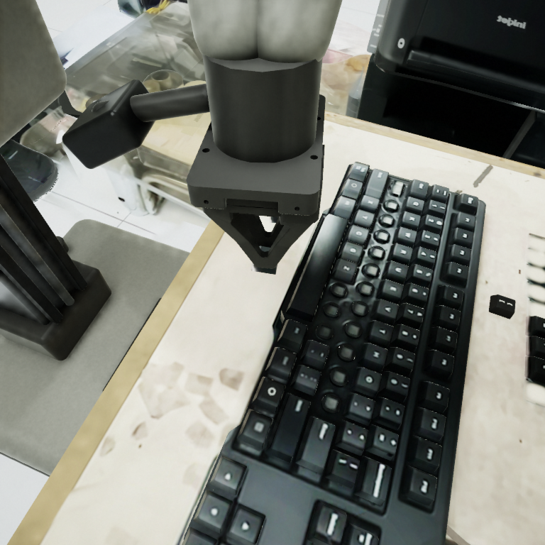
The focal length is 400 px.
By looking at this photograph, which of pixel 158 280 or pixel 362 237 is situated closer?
pixel 362 237

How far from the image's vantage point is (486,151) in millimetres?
783

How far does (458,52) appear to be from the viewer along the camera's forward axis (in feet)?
2.03

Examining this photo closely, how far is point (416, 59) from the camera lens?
0.65m

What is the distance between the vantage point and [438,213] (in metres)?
0.35

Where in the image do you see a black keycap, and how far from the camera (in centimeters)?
[499, 307], 32.1 centimeters

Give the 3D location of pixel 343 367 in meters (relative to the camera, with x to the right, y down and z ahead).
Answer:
(0.050, 0.067, 0.281)

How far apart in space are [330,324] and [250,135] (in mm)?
158

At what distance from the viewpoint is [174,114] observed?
21.3 centimetres

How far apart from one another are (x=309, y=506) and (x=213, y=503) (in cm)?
5.6

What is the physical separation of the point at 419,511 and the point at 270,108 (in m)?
0.24

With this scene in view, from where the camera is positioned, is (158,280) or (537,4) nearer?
(537,4)

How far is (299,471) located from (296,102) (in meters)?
0.21

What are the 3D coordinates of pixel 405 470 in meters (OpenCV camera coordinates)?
(0.082, 0.121, 0.245)

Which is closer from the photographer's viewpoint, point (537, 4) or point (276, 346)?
point (276, 346)

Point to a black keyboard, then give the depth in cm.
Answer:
(397, 316), 30.4 cm

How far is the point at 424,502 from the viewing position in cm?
23.5

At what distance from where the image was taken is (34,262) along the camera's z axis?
56.8 cm

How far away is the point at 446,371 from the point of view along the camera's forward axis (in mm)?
274
